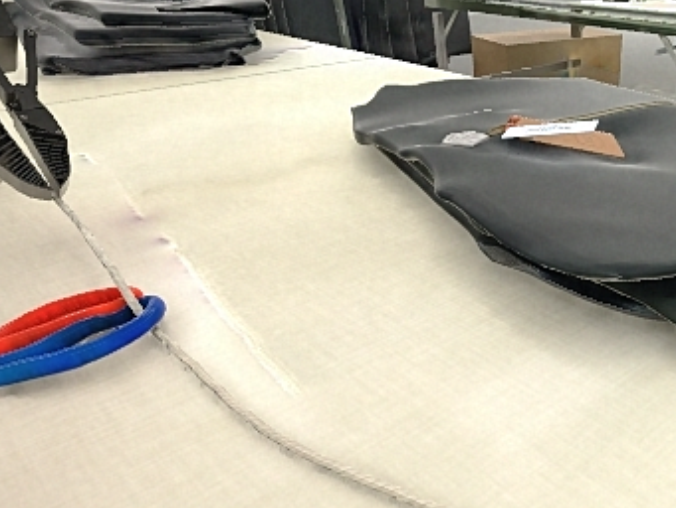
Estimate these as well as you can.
How far is the folded black garment at 94,36 from me, looking through this camera? No need to be exact. Spell it out. one hundred thirty-eight centimetres
Of the surface at 458,118 and the folded dark garment at 599,211, which sits deeper in the scene? the surface at 458,118
Depth order question: does the surface at 631,284 come after the surface at 113,68 going away from the camera? Return a boolean. false
Depth to the surface at 12,167, please. No need to be exact. Spell it out. sixty-one centimetres
Estimate the camera's range to the surface at 228,34. No need to be exact. Spell it out. one hundred thirty-nine centimetres
How far is the surface at 223,22 from where the picture was taken? No need to be exact. Spell it out. one hundred thirty-nine centimetres
From this vantage point, how far off is the surface at 131,30? No need to be exact. Spell it out. one hundred thirty-seven centimetres
